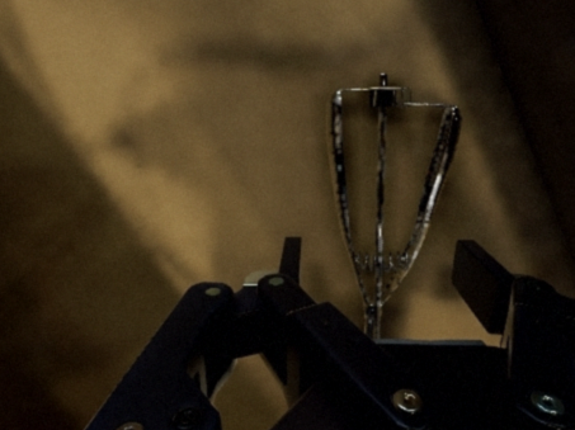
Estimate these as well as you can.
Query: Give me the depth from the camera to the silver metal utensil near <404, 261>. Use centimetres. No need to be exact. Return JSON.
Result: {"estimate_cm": 20}
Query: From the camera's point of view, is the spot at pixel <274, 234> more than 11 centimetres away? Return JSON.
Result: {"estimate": true}
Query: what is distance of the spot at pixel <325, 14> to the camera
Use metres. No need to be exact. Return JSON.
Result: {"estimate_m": 0.17}
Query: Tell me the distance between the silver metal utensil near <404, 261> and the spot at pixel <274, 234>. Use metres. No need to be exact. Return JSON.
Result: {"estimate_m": 0.07}
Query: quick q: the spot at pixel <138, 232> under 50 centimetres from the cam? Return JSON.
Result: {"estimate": true}
